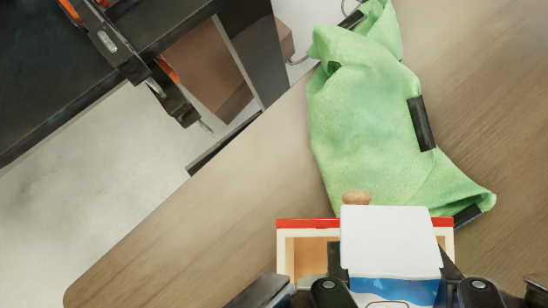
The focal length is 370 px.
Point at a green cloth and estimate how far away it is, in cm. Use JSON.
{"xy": [366, 138], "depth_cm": 31.8}
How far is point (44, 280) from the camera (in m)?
1.038
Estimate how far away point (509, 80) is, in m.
0.342
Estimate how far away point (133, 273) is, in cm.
32.9
